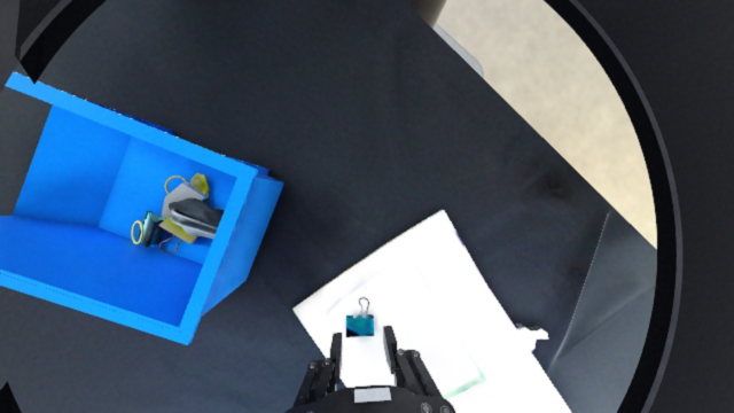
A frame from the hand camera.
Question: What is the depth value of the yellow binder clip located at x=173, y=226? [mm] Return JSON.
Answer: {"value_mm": 180}

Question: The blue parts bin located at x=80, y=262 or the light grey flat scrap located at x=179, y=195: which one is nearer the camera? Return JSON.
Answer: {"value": "blue parts bin"}

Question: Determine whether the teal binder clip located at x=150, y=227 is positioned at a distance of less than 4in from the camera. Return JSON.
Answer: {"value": false}

